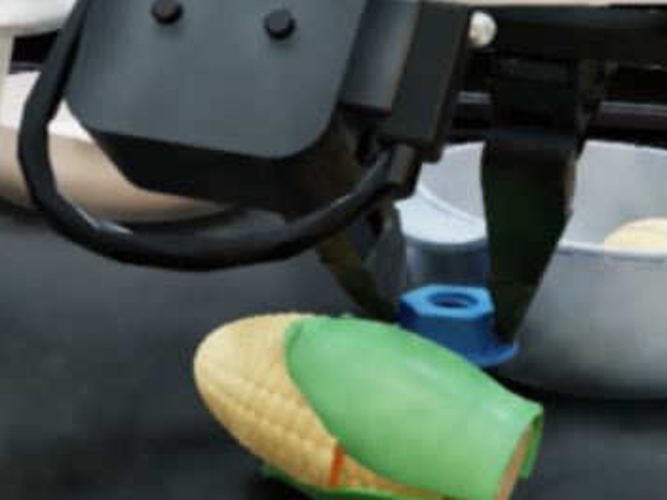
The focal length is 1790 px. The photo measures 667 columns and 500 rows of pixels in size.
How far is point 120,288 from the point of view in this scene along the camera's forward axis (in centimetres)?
56.1

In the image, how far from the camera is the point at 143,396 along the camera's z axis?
1.563 feet

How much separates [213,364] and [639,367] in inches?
4.92

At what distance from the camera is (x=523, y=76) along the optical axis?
37.7 centimetres

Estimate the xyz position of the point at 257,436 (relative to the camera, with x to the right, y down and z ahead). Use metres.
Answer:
(-0.017, 0.042, 0.403)

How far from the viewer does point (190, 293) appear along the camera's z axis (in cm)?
55.9

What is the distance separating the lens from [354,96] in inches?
11.54

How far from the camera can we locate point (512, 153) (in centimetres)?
38.2

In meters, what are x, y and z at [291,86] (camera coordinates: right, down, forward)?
(-0.007, -0.026, 0.292)

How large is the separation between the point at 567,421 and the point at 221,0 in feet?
0.69

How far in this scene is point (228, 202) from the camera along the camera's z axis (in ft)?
1.02

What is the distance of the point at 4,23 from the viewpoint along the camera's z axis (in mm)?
413

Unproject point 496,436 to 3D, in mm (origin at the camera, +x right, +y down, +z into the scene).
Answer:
(35, 40, 387)

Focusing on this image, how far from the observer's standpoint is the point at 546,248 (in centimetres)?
40.3
